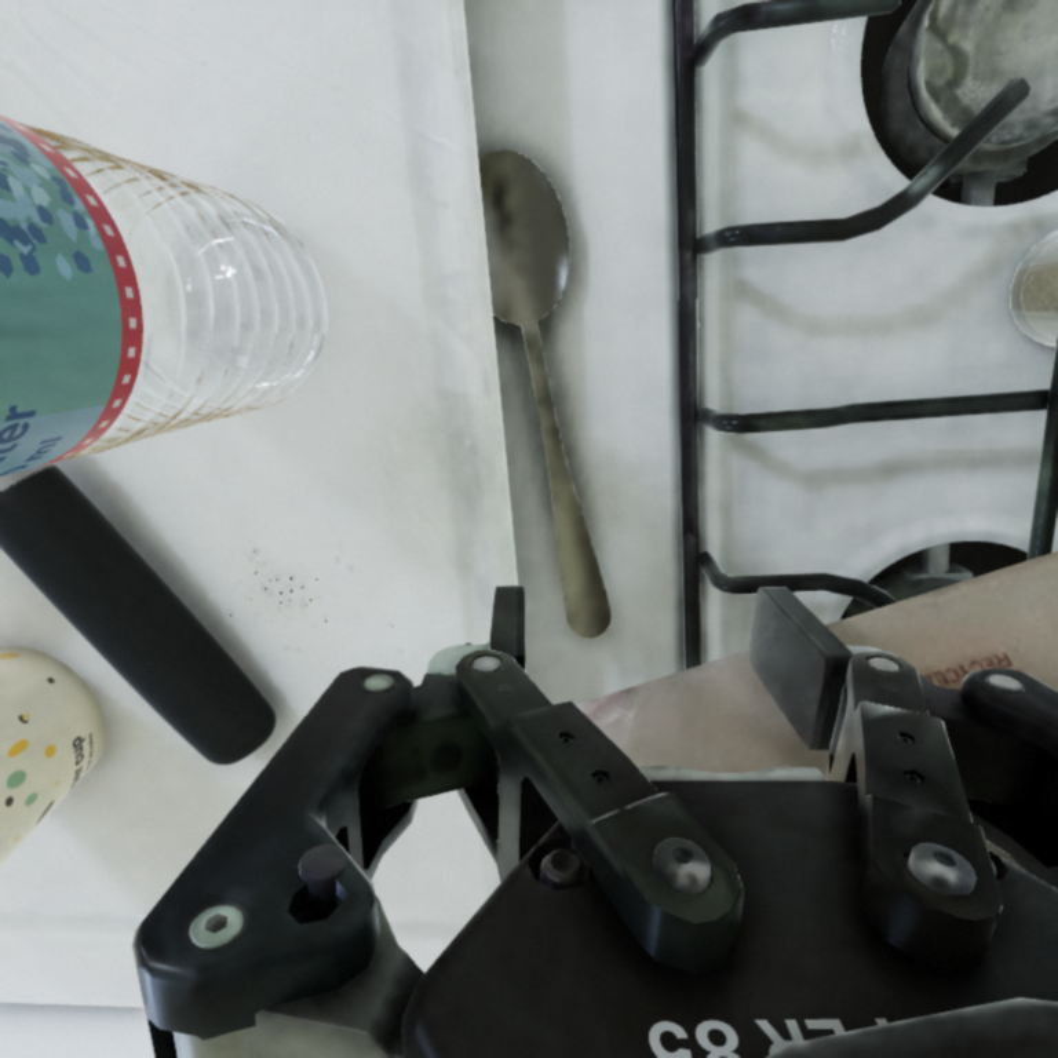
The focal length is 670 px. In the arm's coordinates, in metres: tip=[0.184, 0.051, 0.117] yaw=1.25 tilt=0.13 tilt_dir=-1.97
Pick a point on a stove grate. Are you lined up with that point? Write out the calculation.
Stove grate: at (717, 577)
Where the gripper would land: (621, 513)
Offset right in the picture ≈ 0.034 m
Offset up in the picture ≈ -0.016 m
Picture right, in the arm's axes = (cos(yaw), sin(yaw)) = (cos(1.25), sin(1.25)) = (0.315, 0.949)
Picture up, in the arm's axes = (-sin(yaw), cos(yaw)) = (-0.949, 0.315)
Move = offset right × picture right + offset up × picture up = 0.034 × (0.315, 0.949) + (-0.016) × (-0.949, 0.315) = (0.026, 0.027) m
New position = tip + move = (0.184, 0.051) + (0.026, 0.027) = (0.210, 0.078) m
Length of the move = √(0.026² + 0.027²) = 0.037 m
Lined up (within 0.02 m)? 0.037 ≥ 0.02, so no
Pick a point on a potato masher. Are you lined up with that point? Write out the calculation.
Potato masher: at (109, 575)
Where the gripper would land: (621, 513)
Offset right in the picture ≈ -0.166 m
Offset up in the picture ≈ -0.010 m
Picture right, in the arm's axes = (cos(yaw), sin(yaw)) = (cos(1.25), sin(1.25)) = (0.315, 0.949)
Picture up, in the arm's axes = (-sin(yaw), cos(yaw)) = (-0.949, 0.315)
Move = offset right × picture right + offset up × picture up = -0.166 × (0.315, 0.949) + (-0.010) × (-0.949, 0.315) = (-0.043, -0.161) m
New position = tip + move = (0.184, 0.051) + (-0.043, -0.161) = (0.141, -0.110) m
Length of the move = √((-0.043)² + (-0.161)²) = 0.167 m
Lined up (within 0.02 m)? 0.167 ≥ 0.02, so no
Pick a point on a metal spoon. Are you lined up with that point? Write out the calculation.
Metal spoon: at (522, 250)
Where the gripper would land: (621, 513)
Offset right in the picture ≈ -0.041 m
Offset up in the picture ≈ 0.095 m
Picture right, in the arm's axes = (cos(yaw), sin(yaw)) = (cos(1.25), sin(1.25)) = (0.315, 0.949)
Picture up, in the arm's axes = (-sin(yaw), cos(yaw)) = (-0.949, 0.315)
Move = offset right × picture right + offset up × picture up = -0.041 × (0.315, 0.949) + 0.095 × (-0.949, 0.315) = (-0.103, -0.009) m
New position = tip + move = (0.184, 0.051) + (-0.103, -0.009) = (0.081, 0.042) m
Length of the move = √((-0.103)² + (-0.009)²) = 0.103 m
Lined up (within 0.02 m)? 0.103 ≥ 0.02, so no
